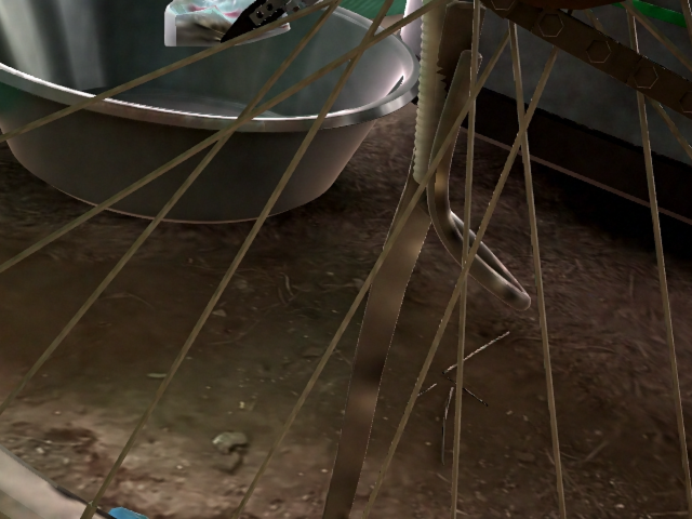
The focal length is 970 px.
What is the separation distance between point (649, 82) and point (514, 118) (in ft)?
2.336

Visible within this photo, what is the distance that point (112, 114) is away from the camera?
67.9 cm

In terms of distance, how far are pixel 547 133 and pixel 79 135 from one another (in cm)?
43.2

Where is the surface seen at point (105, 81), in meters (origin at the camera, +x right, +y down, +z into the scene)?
(-0.250, -0.185, 1.012)

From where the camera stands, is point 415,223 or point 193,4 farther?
point 193,4

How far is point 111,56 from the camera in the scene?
1.014 metres

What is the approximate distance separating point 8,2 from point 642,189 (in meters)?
0.614

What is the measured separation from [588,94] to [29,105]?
1.587 ft

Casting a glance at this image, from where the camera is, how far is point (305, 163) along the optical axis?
786 millimetres

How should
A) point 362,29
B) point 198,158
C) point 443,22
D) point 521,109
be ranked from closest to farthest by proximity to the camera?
point 521,109
point 443,22
point 198,158
point 362,29

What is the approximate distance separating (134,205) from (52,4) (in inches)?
11.92

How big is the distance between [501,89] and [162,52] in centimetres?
36.4

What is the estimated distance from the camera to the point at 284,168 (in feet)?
2.542

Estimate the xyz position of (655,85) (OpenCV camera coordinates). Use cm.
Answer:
(7.4, -4.1, 23.1)

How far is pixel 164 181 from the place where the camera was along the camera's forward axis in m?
0.754

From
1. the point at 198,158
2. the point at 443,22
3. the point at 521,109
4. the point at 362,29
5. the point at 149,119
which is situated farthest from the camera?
the point at 362,29

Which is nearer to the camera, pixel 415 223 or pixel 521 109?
pixel 521 109

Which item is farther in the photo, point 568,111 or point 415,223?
point 568,111

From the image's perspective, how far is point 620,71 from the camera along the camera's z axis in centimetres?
23.1

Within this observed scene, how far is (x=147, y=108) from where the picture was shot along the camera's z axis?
0.682 metres

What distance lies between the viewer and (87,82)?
0.999 meters

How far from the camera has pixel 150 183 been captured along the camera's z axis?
0.756m

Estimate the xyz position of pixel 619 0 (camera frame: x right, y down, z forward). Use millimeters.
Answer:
(63, -60, 224)
